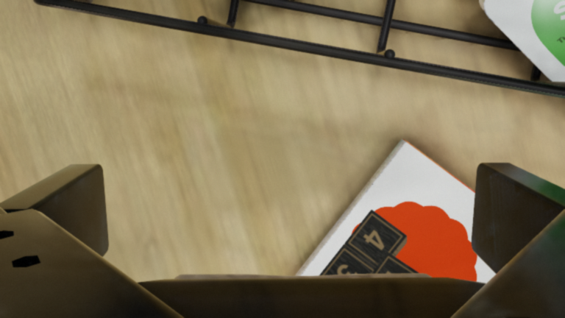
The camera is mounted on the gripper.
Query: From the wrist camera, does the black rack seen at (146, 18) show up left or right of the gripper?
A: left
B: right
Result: A
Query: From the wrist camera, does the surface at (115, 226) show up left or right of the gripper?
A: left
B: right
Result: A
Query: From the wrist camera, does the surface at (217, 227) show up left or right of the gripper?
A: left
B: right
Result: A
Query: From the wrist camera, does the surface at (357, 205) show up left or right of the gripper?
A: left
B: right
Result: B
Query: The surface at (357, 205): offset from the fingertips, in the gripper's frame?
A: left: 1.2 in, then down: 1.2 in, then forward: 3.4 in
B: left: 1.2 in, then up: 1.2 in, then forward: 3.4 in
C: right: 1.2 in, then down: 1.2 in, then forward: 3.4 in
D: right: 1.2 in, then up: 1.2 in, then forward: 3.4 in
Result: C
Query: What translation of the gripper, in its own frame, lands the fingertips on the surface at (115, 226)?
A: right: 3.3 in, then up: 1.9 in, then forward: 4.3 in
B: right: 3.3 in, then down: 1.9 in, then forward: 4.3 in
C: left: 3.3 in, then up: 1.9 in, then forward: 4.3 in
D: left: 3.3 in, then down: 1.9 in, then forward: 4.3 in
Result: D
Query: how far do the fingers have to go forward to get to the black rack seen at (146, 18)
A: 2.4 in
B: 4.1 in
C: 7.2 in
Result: A
